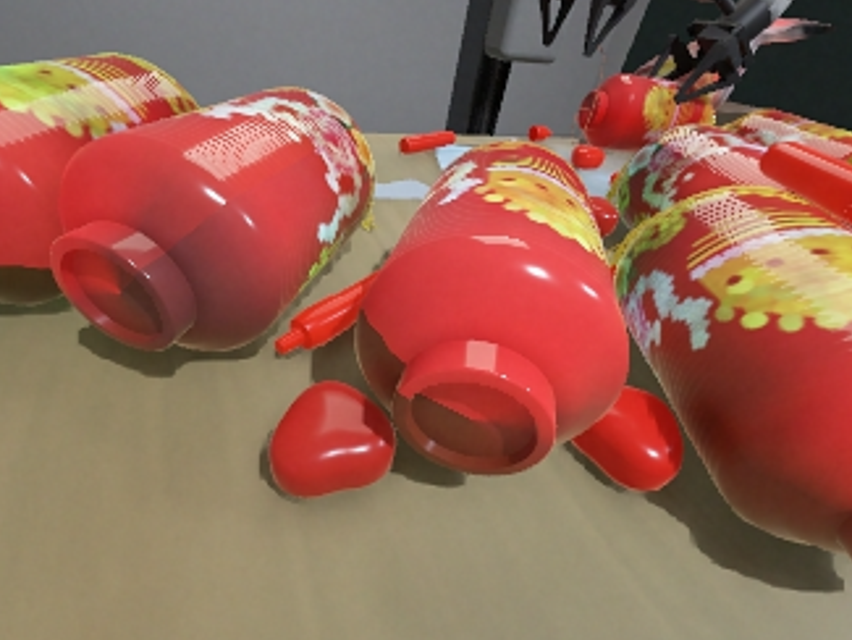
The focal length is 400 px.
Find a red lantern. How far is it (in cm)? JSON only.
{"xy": [509, 289], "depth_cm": 12.5}
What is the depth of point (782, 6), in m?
0.564
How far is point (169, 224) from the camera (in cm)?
15.2
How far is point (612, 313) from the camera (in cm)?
13.0
